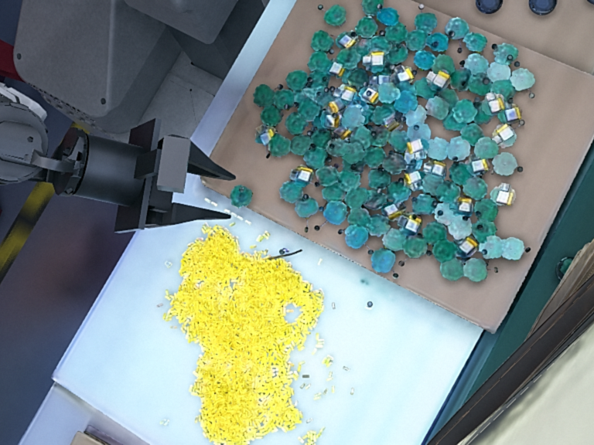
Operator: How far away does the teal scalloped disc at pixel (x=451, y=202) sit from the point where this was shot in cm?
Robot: ~85.0 cm.
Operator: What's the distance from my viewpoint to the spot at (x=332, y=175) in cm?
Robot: ~87.4 cm.
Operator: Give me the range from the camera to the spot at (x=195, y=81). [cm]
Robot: ~145.7 cm.
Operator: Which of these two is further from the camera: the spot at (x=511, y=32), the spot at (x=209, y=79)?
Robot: The spot at (x=209, y=79).
